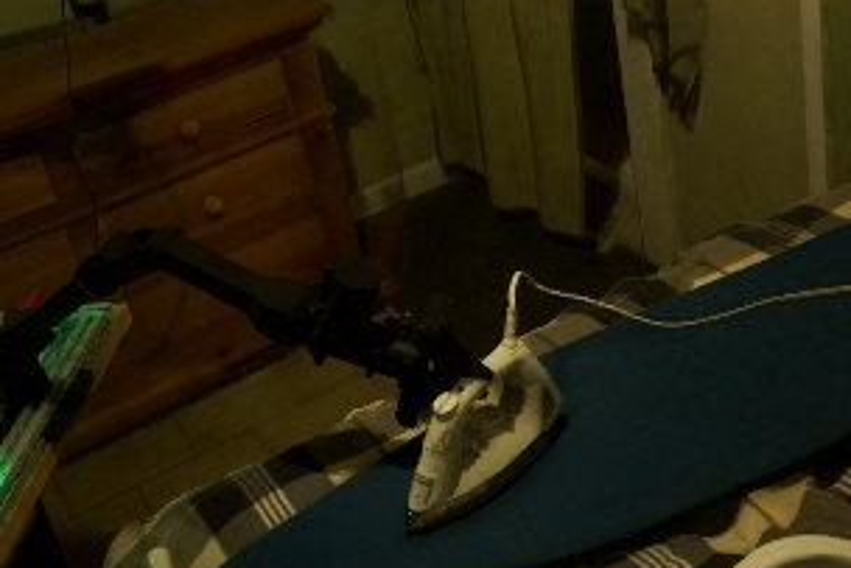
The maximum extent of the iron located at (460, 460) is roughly 0.2 meters.
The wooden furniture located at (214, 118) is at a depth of 2.7 meters.
